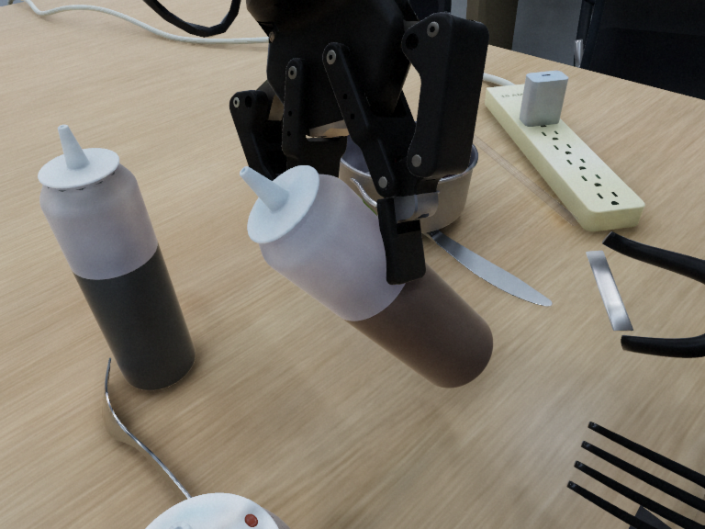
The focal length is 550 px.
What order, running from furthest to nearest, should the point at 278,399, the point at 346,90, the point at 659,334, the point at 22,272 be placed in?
the point at 22,272 > the point at 659,334 > the point at 278,399 > the point at 346,90

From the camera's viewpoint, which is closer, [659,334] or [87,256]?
[87,256]

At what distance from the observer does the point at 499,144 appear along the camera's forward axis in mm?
585

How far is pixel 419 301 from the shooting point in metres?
0.253

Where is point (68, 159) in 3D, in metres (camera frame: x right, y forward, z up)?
(-0.140, 0.268, 0.052)

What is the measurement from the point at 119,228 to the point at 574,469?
10.85 inches

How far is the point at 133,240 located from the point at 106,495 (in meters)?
0.142

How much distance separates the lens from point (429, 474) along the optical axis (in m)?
0.302

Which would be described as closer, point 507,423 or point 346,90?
point 346,90

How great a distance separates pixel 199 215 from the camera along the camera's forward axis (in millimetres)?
507

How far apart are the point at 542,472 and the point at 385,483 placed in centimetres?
8.7

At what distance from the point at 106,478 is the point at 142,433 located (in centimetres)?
3.1

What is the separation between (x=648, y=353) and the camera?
0.217 m

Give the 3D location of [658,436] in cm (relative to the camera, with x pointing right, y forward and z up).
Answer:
(17.6, 31.3, -9.9)

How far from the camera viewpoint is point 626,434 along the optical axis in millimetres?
315

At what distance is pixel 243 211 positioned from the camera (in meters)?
0.508

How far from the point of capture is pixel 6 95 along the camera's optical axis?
0.751m

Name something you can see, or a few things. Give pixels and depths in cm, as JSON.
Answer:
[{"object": "white power strip", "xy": [593, 205], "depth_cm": 45.4}, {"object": "silver knife", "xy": [509, 279], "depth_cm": 41.9}, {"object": "black utensil", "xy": [675, 493], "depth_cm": 15.8}, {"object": "squeeze bottle", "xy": [351, 253], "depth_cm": 22.2}]
